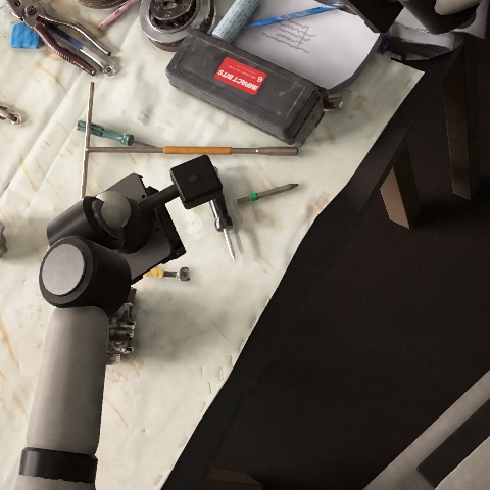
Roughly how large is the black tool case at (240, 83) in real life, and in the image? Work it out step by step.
True size ≈ 20.6 cm
Edge pixels: (176, 51), (310, 118)
Size in pixels = √((310 − 176)² + (118 − 51)²) = 150 px
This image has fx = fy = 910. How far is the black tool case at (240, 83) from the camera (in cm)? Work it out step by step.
Depth = focal length × true size ÷ size in pixels = 910 × 20.6 ÷ 150 = 125.0 cm
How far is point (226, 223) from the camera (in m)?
1.183
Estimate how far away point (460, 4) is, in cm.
74.9
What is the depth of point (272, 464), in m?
1.907
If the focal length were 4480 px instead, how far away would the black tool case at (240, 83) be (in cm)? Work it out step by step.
Depth = focal length × true size ÷ size in pixels = 4480 × 20.6 ÷ 150 = 615.3 cm
